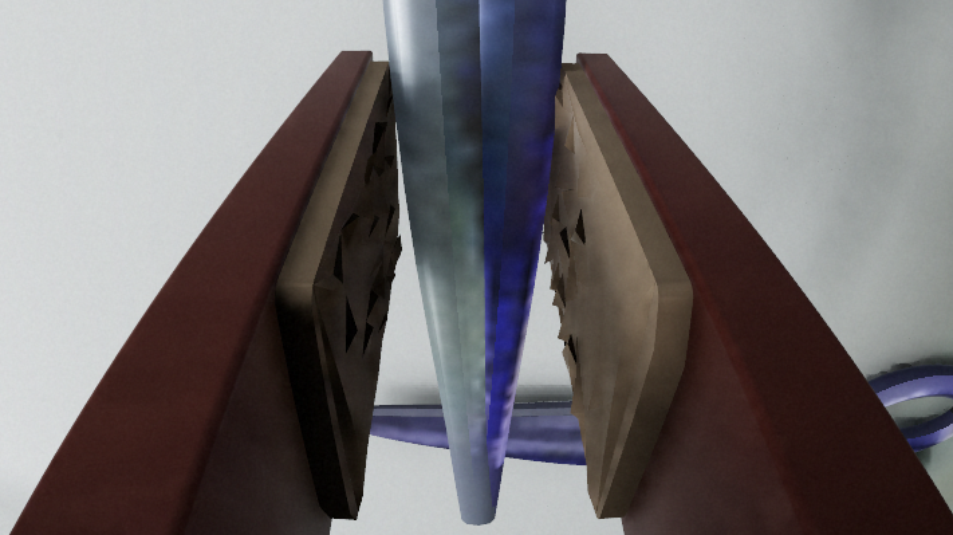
> I want to know how far the purple scissors at column 952, row 388 is from the camera.
170 mm
> Vertical misalignment, gripper frame, to the purple scissors at column 952, row 388: how much and which way?
115 mm down
> Where's the purple scissors at column 952, row 388 relative to the claw, left or right?
right
